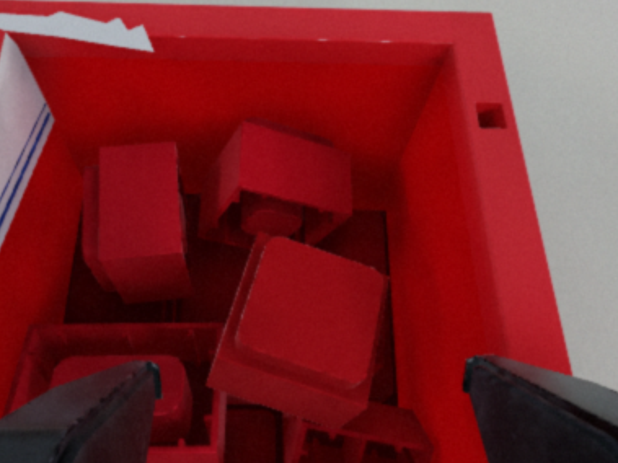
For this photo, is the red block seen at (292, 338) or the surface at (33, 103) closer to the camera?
the red block seen at (292, 338)
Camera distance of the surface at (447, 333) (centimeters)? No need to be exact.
13 centimeters
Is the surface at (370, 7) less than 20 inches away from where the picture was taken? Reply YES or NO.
YES
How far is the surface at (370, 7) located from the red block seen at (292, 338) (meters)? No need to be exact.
0.18 meters
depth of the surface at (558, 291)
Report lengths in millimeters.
196 millimeters
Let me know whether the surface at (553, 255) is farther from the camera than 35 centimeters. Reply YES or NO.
NO
